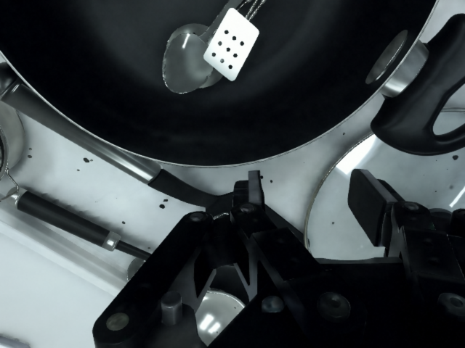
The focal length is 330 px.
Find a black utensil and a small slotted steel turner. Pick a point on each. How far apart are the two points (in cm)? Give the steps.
Black utensil: at (65, 221), depth ≈ 30.8 cm
Small slotted steel turner: at (230, 23), depth ≈ 25.2 cm
Offset in the image plane ≈ 22.4 cm
Depth offset = 30.8 - 25.2 = 5.6 cm
Straight-line distance = √(offset in the image plane² + depth offset²) = √(22.4² + 5.6²) = 23.1 cm
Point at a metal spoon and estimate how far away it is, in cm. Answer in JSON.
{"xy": [192, 69], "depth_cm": 26.2}
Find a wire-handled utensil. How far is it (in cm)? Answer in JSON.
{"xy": [200, 30], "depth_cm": 26.1}
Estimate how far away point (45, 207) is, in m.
0.304
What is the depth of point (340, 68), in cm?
24.2
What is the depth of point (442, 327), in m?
0.068
